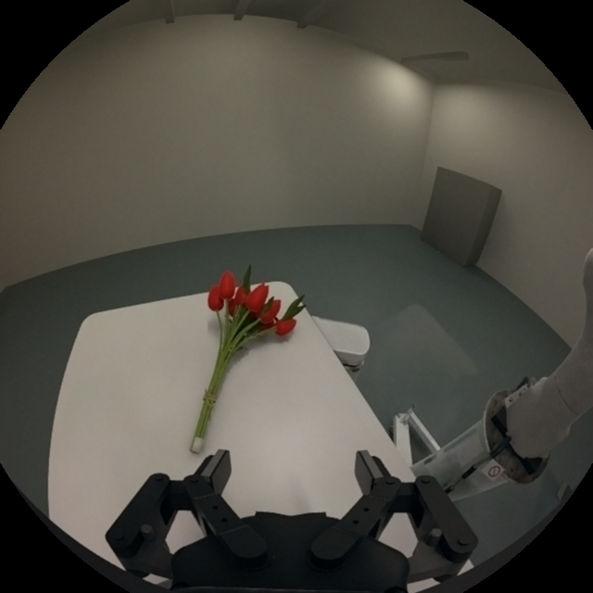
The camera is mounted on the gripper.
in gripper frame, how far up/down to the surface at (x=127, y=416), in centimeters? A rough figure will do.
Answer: down by 7 cm
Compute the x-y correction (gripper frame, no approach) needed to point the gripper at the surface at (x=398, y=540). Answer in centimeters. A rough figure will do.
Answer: right by 14 cm and down by 20 cm
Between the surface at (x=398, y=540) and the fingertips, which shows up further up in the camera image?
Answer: the fingertips
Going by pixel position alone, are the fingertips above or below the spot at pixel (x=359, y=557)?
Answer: above
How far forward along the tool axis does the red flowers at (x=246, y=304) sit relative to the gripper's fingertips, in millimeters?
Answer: 248 mm
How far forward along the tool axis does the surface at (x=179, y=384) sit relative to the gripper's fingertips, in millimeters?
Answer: 224 mm
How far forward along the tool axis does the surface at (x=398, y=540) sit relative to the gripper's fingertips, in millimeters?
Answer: 59 mm
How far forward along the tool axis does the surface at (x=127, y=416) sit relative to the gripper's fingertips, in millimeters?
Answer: 160 mm
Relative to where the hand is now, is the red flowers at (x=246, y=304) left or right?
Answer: left
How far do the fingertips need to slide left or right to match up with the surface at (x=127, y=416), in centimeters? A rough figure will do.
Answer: left by 28 cm
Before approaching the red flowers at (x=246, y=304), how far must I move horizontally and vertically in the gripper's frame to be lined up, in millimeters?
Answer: left by 83 mm and up by 135 mm
